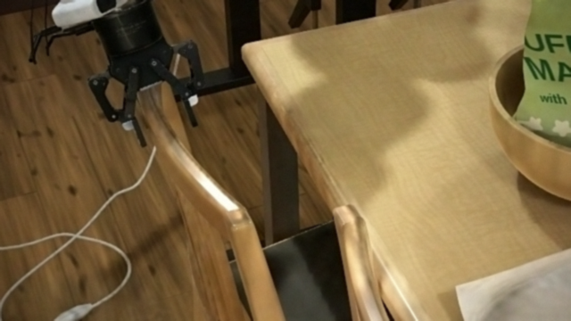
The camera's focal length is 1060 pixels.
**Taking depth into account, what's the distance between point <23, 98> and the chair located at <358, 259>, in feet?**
Around 6.6 ft.

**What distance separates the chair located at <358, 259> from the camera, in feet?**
Around 3.6 ft.

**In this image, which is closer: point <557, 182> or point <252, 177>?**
Point <557, 182>.

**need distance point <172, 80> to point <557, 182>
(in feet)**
Around 1.6 ft.

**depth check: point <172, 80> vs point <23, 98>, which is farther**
Point <23, 98>.

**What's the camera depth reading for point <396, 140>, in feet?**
Around 4.8 ft.

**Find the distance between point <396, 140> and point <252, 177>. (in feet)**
Around 4.0 ft.

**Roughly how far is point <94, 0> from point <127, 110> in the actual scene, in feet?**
Around 0.5 ft.

